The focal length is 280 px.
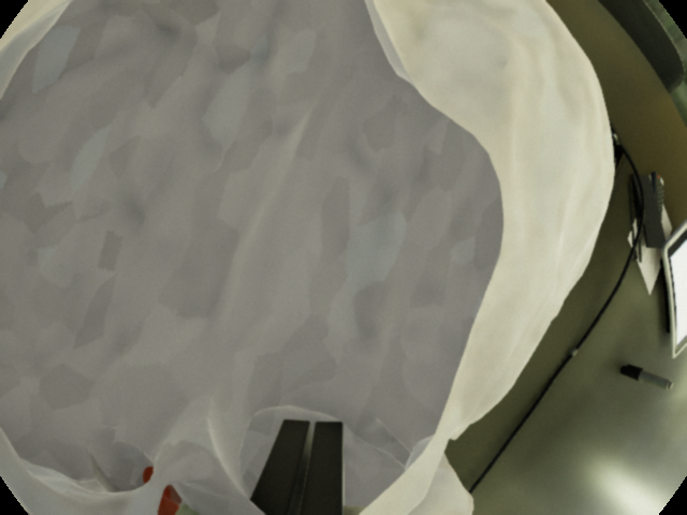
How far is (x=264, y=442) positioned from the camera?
0.232 feet

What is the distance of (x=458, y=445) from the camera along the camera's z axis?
29.0cm

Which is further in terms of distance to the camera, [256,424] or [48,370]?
[256,424]

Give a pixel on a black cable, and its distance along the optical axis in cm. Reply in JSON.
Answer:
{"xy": [641, 225], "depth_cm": 24.2}

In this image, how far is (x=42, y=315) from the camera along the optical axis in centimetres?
3.5

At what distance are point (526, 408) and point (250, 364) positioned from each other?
41.0cm

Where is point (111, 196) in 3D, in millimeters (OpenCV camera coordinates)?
(-58, -15, 52)

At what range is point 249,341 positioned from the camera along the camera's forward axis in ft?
0.158

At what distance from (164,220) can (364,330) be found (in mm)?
52

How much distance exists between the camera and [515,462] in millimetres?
292

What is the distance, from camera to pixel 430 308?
0.060 meters

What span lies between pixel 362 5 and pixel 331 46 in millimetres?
11

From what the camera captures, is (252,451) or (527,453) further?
(527,453)

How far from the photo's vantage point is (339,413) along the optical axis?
0.060 metres

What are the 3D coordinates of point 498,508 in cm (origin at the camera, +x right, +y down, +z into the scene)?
(26.8, 43.3, 29.1)

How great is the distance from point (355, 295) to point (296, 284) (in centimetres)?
1.6

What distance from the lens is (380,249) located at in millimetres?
66

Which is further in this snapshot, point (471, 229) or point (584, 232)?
point (471, 229)
